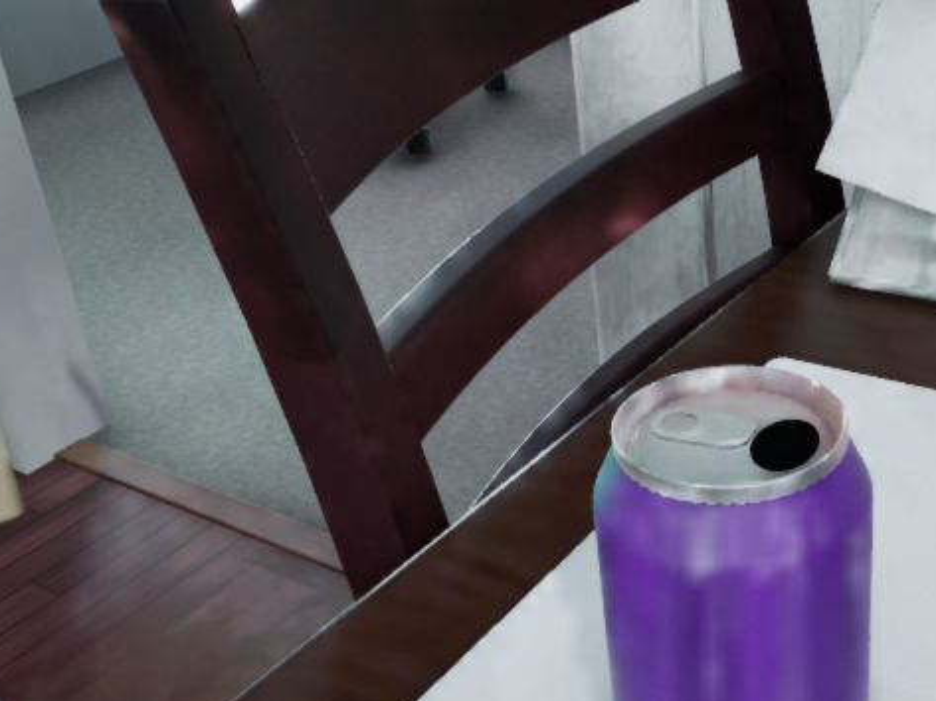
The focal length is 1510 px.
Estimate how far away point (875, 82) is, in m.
0.66
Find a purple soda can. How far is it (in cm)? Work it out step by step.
Pixel: (693, 571)
Opposite edges: (604, 620), (870, 620)
Size in pixels = 870 - 604 = 266 px
Actual size ≈ 6.3 cm
Distance = focal length * actual size / size in pixels = 1510 * 6.3 / 266 = 35.8 cm
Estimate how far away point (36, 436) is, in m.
2.11
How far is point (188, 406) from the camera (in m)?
2.23
